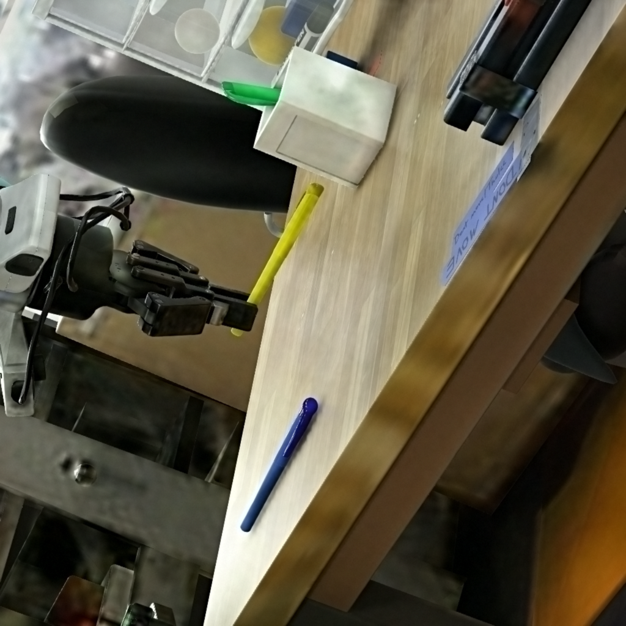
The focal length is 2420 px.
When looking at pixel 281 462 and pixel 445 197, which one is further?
pixel 281 462

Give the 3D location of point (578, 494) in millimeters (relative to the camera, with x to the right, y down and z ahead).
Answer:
(405, 277, 3682)

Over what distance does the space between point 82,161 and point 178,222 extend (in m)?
0.560

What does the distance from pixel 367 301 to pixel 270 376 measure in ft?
0.987

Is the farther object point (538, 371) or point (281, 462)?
point (538, 371)

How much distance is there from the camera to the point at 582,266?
1.610 meters

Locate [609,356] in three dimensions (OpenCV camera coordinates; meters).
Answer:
(0.408, 0.059, 3.323)

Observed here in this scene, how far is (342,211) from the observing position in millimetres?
2086

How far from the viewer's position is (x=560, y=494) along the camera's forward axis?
3.766 meters

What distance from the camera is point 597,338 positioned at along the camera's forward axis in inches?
128.89

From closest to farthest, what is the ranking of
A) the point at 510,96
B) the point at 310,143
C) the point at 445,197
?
the point at 510,96 < the point at 445,197 < the point at 310,143

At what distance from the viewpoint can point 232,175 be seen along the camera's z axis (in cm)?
314.8

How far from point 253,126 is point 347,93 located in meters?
1.082

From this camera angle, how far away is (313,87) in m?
2.014

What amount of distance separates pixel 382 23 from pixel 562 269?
2.253 ft

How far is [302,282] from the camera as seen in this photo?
7.027 feet

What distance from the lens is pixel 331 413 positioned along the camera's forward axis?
1812mm

